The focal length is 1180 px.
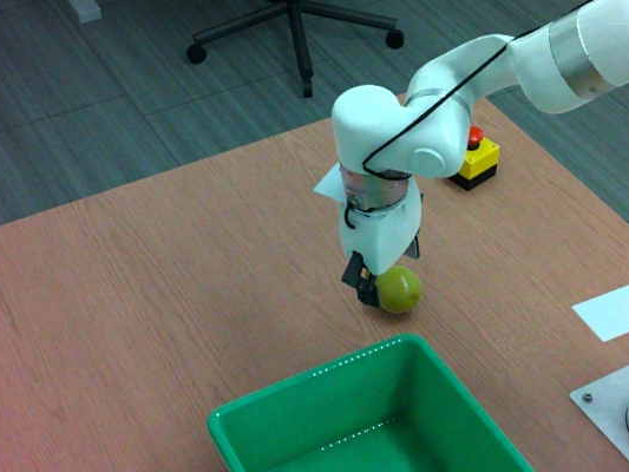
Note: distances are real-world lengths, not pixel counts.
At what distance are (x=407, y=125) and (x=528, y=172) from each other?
2.221 feet

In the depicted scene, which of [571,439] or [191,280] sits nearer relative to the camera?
[571,439]

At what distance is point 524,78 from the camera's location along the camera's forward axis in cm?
119.8

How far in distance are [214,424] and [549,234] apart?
2.232 ft

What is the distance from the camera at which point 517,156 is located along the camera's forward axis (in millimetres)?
1938

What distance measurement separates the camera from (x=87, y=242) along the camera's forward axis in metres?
1.778

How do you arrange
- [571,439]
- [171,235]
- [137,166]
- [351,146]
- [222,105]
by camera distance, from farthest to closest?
1. [222,105]
2. [137,166]
3. [171,235]
4. [571,439]
5. [351,146]

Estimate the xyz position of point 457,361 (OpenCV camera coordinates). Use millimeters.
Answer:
(194, 171, 1602)

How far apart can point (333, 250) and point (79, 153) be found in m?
1.534

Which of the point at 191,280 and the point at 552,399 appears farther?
the point at 191,280

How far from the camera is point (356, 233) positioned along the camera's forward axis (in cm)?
139.7

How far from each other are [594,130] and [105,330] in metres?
1.945

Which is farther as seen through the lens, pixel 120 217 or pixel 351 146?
pixel 120 217

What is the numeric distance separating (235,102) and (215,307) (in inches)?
67.13

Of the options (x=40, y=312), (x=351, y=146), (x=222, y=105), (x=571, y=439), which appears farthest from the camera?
(x=222, y=105)

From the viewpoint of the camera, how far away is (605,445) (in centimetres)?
149.7

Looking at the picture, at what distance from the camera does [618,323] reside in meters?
1.655

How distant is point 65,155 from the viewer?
3.130 m

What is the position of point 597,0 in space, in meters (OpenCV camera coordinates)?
(0.280, -0.233, 1.165)

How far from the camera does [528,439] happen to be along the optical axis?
150.3 centimetres

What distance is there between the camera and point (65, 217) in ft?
5.970

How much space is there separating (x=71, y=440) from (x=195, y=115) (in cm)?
186.3

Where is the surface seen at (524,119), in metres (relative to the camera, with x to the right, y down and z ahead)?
(0.581, -0.321, 3.256)
